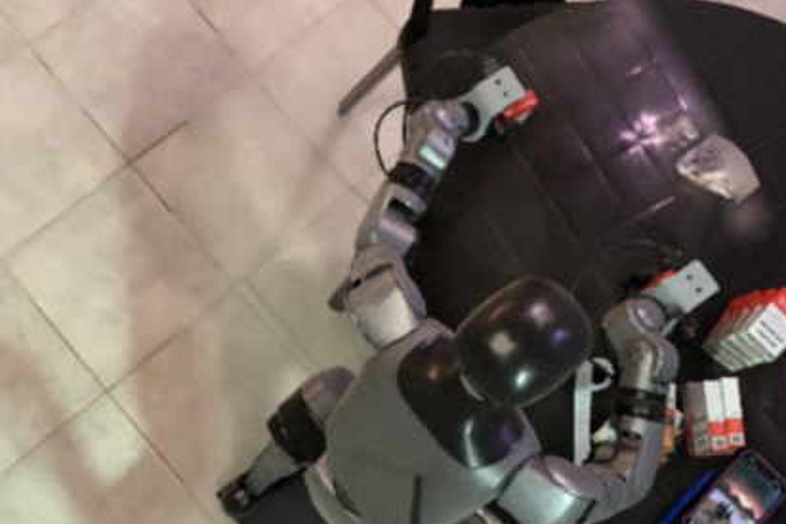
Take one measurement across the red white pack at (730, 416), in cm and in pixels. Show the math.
Actual size ≈ 9.6 cm
Endpoints: (728, 377), (732, 449)
Size in the image = √((732 - 728)² + (449 - 377)²) = 72 px
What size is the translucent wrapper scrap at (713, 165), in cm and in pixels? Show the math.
Actual size ≈ 10.0 cm
Endpoints: (698, 145), (739, 200)
Size in the image = √((739 - 698)² + (200 - 145)²) = 69 px
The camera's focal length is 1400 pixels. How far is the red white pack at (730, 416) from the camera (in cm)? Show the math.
Depth = focal length × actual size / size in the image = 1400 × 9.6 / 72 = 186.7 cm
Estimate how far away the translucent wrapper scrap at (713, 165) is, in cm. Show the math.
Depth = focal length × actual size / size in the image = 1400 × 10.0 / 69 = 202.9 cm
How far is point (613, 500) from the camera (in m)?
1.59
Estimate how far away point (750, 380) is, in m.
1.97
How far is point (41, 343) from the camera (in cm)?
260.7
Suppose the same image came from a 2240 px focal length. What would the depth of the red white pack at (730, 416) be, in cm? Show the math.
Depth = focal length × actual size / size in the image = 2240 × 9.6 / 72 = 298.7 cm
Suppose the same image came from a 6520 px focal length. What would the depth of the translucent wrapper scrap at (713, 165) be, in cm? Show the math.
Depth = focal length × actual size / size in the image = 6520 × 10.0 / 69 = 944.9 cm
